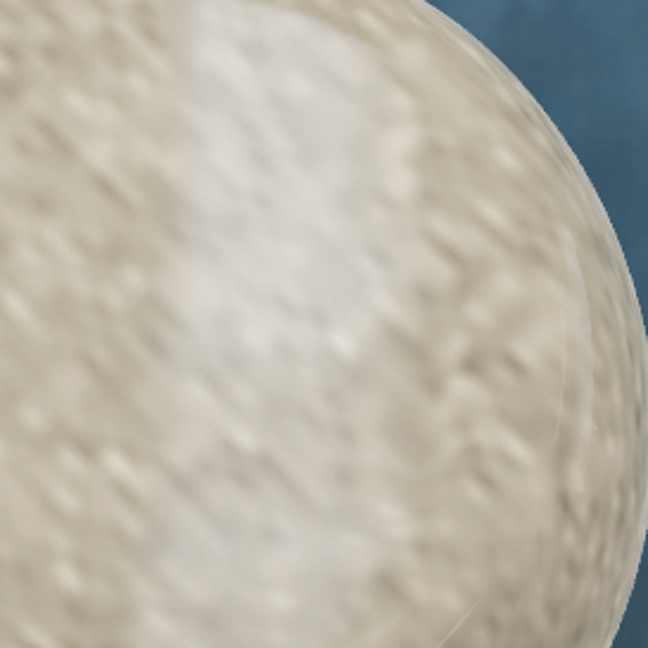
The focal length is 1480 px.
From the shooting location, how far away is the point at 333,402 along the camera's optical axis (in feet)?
0.387

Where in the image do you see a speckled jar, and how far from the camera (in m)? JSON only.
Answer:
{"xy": [186, 324], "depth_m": 0.120}

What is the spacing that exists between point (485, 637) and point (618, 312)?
3.1 centimetres

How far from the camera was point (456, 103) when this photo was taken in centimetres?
12.7

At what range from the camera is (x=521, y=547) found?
11.6cm

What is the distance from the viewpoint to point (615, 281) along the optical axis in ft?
0.427

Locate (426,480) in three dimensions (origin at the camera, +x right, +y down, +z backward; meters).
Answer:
(0.008, 0.012, -0.116)

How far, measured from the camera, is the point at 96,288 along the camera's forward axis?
0.120 metres

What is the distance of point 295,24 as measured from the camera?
12.9 cm

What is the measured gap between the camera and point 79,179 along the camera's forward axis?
0.123 m

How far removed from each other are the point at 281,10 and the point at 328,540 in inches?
1.85

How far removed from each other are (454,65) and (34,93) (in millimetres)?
37

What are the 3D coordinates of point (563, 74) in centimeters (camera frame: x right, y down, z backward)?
(3.7, -3.9, -22.9)

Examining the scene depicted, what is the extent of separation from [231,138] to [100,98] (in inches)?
0.47

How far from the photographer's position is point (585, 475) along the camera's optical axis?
0.394ft
